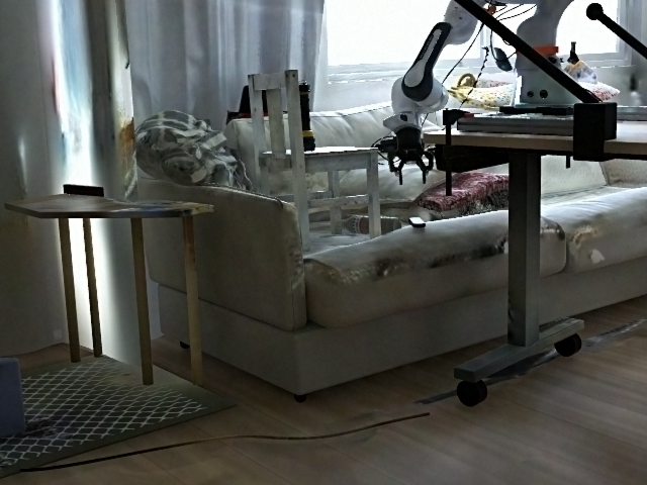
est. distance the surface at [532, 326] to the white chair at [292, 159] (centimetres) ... 85
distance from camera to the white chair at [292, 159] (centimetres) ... 280
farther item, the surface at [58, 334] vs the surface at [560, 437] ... surface at [58, 334]
